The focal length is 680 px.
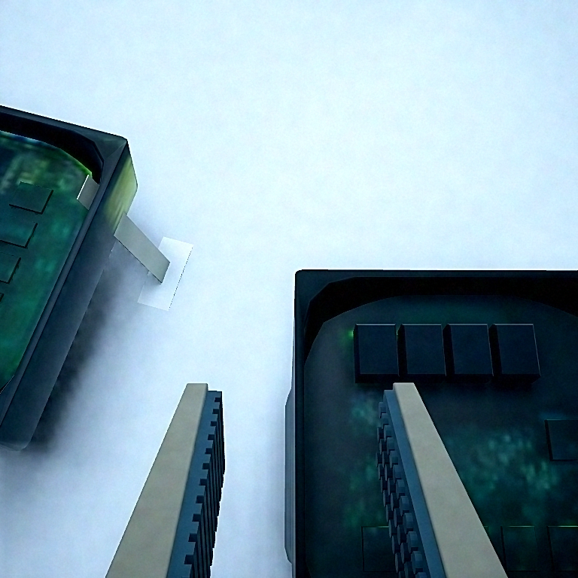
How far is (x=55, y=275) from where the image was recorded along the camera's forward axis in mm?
184

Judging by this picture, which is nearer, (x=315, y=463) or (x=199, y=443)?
(x=199, y=443)

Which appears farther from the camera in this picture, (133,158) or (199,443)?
(133,158)

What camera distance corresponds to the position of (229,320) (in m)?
0.22

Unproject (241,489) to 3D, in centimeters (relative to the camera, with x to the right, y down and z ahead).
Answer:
(-1.4, 6.0, 20.3)

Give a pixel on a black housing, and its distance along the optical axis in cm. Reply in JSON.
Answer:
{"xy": [27, 403], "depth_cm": 17.2}

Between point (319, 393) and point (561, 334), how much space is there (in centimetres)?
6.6

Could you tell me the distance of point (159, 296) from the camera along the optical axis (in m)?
0.23

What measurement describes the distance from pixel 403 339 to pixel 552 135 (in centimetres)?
12.6

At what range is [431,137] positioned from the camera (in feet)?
0.82

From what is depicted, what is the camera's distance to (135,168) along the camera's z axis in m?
0.24

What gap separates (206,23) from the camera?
26.8 cm

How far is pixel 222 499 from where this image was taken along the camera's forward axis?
20.2 cm

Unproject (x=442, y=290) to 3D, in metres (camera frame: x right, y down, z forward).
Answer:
(0.041, 0.000, 0.181)

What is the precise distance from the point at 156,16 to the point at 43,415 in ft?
0.53

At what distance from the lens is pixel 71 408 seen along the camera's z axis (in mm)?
212

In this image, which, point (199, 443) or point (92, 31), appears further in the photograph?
point (92, 31)

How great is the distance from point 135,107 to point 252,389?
0.12 m
